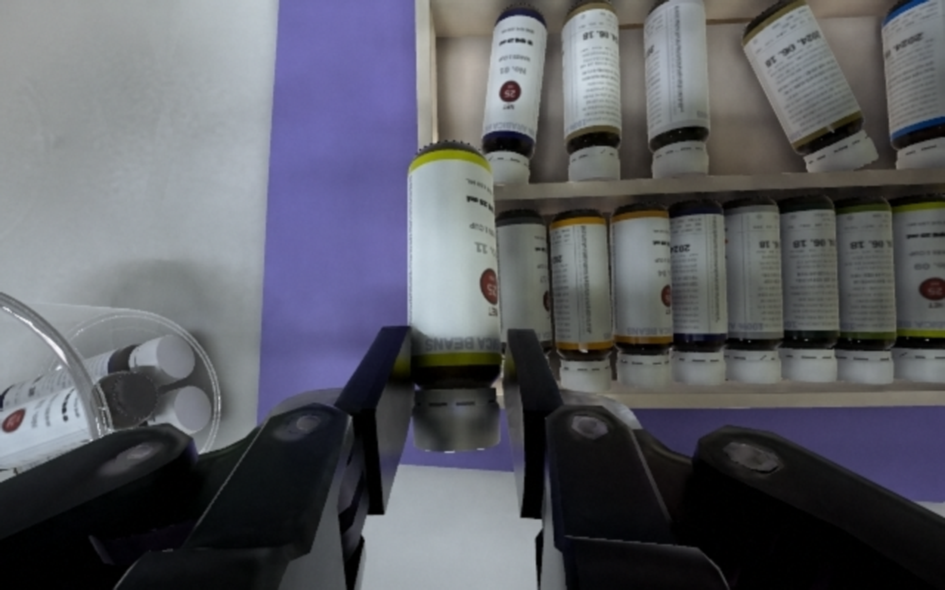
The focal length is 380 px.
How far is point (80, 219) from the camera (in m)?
0.20
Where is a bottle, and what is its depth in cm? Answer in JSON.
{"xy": [579, 251], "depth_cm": 16.0}
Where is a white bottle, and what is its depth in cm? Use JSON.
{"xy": [436, 196], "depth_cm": 9.7}
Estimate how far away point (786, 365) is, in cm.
16.4
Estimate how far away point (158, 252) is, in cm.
19.4
